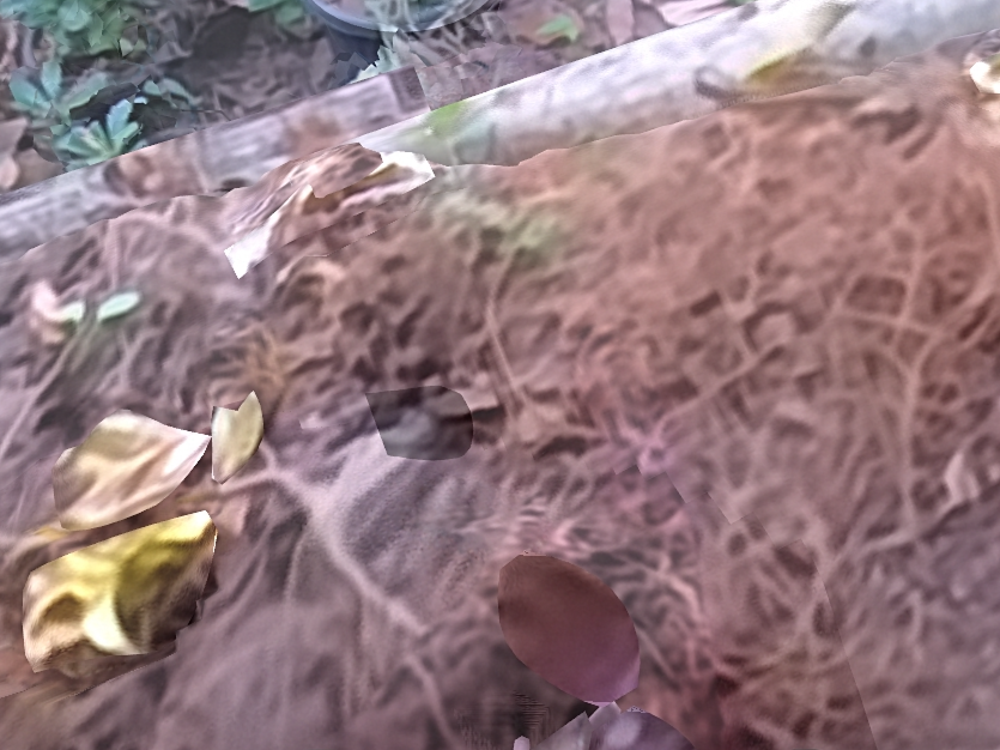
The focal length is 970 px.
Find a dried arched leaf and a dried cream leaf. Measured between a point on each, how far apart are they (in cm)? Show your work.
Dried arched leaf: at (286, 229), depth ≈ 26.7 cm
Dried cream leaf: at (146, 448), depth ≈ 23.5 cm
Difference across the image ≈ 6.3 cm
Depth difference = 26.7 − 23.5 = 3.2 cm
Straight-line distance = √(difference across the image² + depth difference²) = √(6.3² + 3.2²) = 7.1 cm
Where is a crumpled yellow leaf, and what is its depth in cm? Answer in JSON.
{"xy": [115, 586], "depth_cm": 20.0}
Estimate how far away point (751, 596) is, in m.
0.195
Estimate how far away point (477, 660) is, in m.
0.160
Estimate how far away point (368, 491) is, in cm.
21.9
